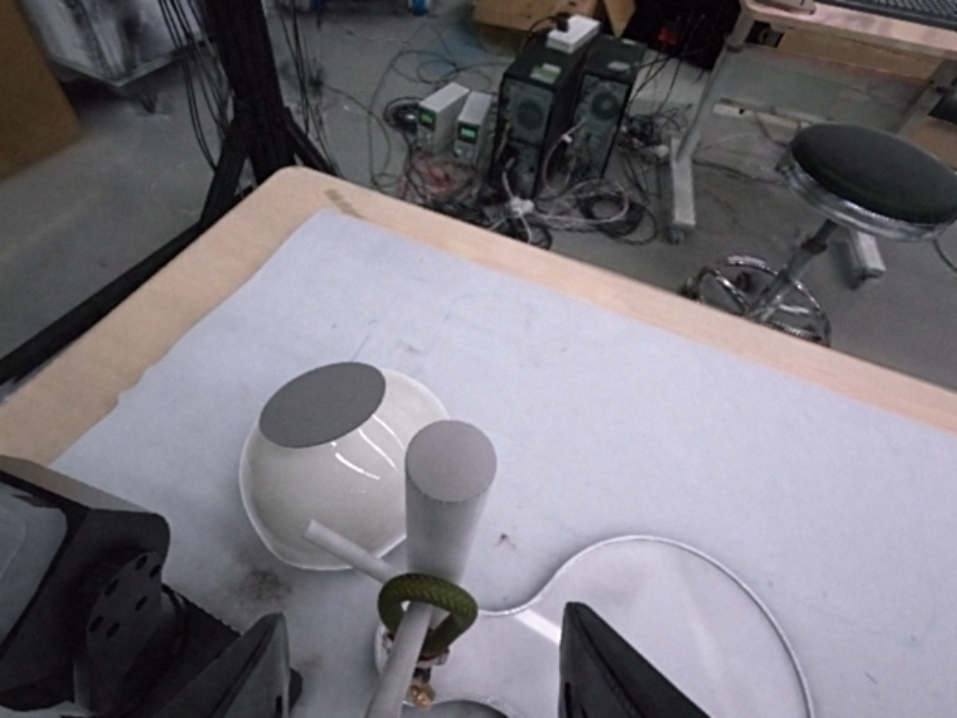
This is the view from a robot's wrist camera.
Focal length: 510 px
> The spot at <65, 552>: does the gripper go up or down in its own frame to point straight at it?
down
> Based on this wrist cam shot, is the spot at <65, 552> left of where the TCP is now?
Yes.
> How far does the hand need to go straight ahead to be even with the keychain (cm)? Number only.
4.5
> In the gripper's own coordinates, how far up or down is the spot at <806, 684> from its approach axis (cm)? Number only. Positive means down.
20.5
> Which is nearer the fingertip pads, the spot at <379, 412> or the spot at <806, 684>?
spot at <379, 412>
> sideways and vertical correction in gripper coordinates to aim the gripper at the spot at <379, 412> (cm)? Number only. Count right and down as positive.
(-2.8, 4.5)
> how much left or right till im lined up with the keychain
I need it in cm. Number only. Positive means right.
-0.3
